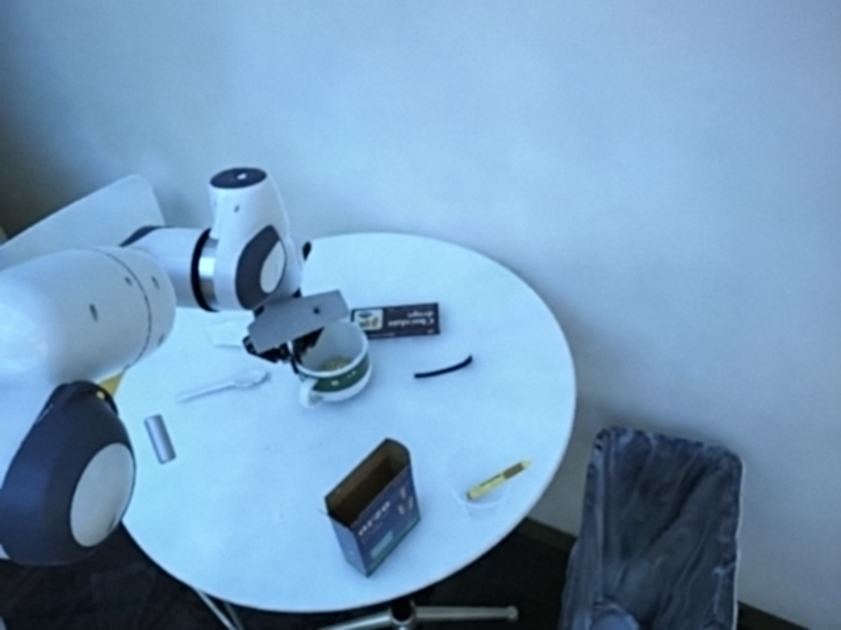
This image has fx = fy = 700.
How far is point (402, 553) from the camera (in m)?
0.919
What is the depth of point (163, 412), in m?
1.132
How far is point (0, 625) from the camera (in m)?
0.473
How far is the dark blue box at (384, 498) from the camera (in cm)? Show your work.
Actual span ≈ 13.3 cm
Endpoints: (339, 544), (412, 471)
Span in pixels = sqrt((412 - 339)^2 + (544 - 471)^2) = 103 px
Distance from the camera = focal length * actual span / span in pixels = 700 * 13.3 / 103 = 90.4 cm
